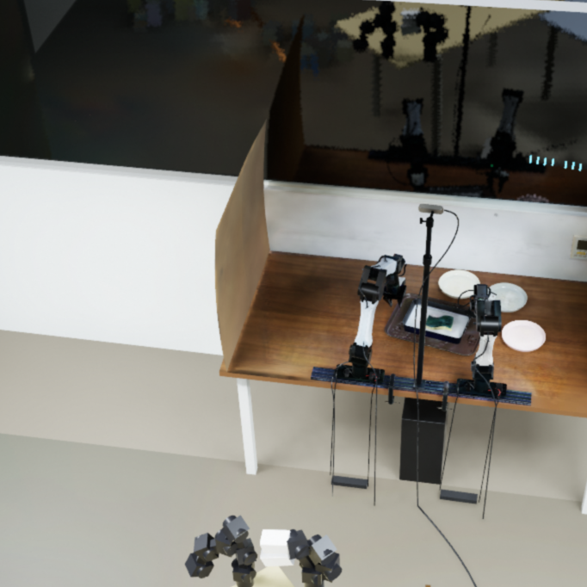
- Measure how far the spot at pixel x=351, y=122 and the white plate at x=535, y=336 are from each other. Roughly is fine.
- 4 feet
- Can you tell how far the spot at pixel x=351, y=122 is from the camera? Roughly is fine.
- 16 feet
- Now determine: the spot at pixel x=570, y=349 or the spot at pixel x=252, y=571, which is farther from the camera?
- The spot at pixel x=570, y=349
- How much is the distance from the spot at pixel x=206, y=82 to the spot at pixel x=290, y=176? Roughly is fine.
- 2 feet
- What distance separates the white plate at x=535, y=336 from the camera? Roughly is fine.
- 16 feet
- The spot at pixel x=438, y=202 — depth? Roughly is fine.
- 16 feet
